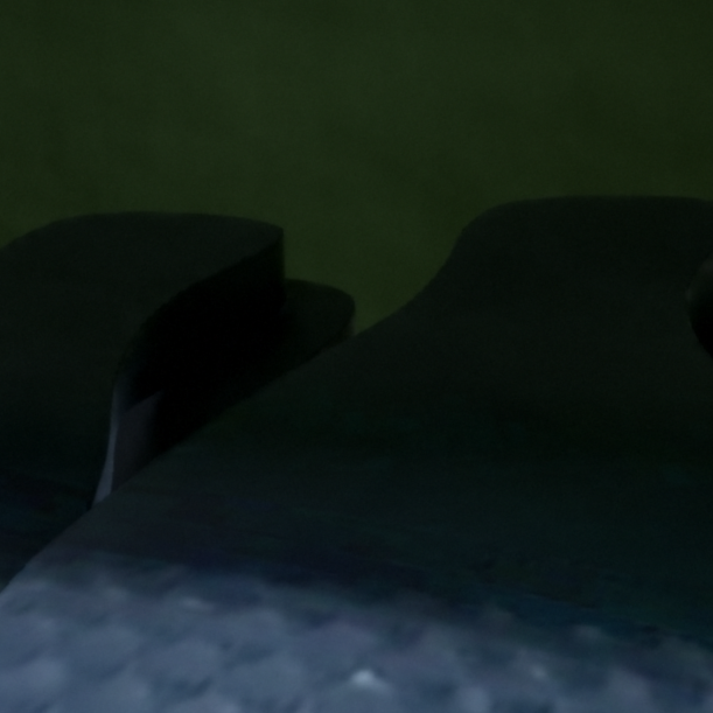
Who's farther from the camera here, the point at <156, 409> or the sole at <352, 700>?
a. the sole at <352, 700>
b. the point at <156, 409>
b
Let me know the depth of the point at <235, 104>.
a. 366.4 cm
b. 178.0 cm
c. 86.5 cm
c
Is it more than 19 cm from the camera to the point at <253, 568>?
a. No
b. Yes
a
Tell which is farther away: the point at <208, 605> or the point at <479, 223>.
a. the point at <479, 223>
b. the point at <208, 605>
a
